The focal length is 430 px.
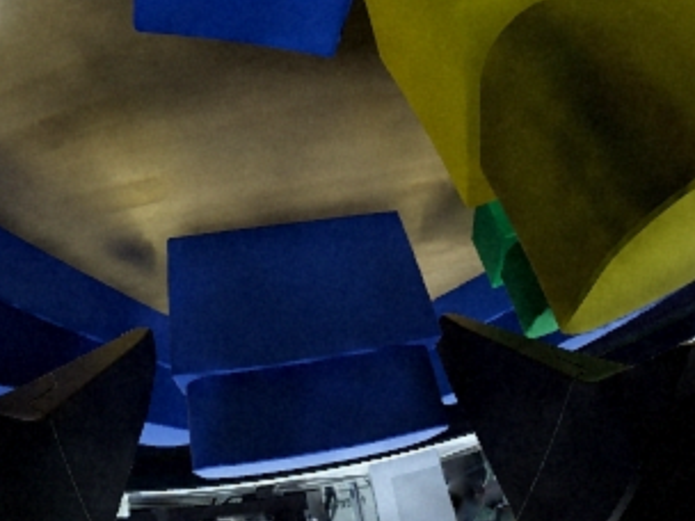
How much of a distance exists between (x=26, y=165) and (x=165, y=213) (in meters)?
0.036

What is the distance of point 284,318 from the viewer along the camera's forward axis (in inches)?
3.82

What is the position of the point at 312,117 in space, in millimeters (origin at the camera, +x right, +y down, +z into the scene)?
(-7, -29, 85)

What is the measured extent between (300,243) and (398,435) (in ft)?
0.172

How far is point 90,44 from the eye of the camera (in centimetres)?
5.7

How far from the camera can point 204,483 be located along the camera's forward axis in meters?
0.344

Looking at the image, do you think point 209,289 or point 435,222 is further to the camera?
point 435,222

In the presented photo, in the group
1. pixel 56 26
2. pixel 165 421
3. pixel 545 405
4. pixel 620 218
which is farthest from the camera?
pixel 165 421

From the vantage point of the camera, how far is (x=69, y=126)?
2.69 inches

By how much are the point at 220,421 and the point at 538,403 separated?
64 mm

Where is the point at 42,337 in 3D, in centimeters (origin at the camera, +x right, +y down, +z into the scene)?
(-7.4, 2.0, 8.6)

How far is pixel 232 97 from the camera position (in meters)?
0.076

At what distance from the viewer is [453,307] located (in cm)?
17.3

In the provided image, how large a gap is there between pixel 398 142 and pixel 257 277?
0.046 m

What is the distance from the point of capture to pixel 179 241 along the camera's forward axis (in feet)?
0.342

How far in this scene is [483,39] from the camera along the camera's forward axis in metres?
0.035

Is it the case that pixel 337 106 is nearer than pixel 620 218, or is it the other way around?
pixel 620 218
